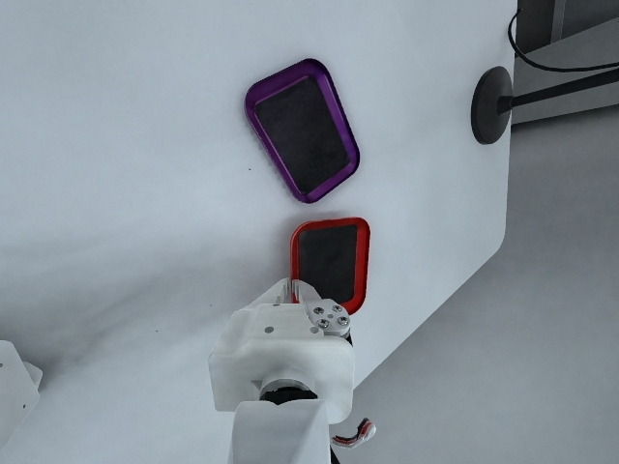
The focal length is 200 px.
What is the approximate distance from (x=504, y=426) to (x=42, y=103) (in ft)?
1.773

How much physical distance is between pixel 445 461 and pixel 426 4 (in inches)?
21.49

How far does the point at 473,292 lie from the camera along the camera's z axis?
445 millimetres

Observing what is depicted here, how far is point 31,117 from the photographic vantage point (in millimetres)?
115

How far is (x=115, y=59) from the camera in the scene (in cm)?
12.6

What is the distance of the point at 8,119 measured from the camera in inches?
4.40

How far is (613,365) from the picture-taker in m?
0.278

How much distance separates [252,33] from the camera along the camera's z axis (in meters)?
0.157

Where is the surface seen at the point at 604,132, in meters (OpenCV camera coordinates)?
(1.403, -0.472, 0.963)

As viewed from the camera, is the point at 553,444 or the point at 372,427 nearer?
the point at 372,427

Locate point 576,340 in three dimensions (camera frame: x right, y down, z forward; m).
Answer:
(0.416, 0.169, 0.315)

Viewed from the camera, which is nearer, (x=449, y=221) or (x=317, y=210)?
(x=317, y=210)

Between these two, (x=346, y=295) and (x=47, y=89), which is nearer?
(x=47, y=89)

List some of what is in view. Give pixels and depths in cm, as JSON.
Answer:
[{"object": "purple dish", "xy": [311, 105], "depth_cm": 18.8}]

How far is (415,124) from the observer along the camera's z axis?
0.259 meters

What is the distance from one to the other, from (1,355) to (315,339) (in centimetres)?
14.6

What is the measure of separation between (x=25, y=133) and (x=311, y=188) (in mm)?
188

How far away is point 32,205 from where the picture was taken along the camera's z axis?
122mm
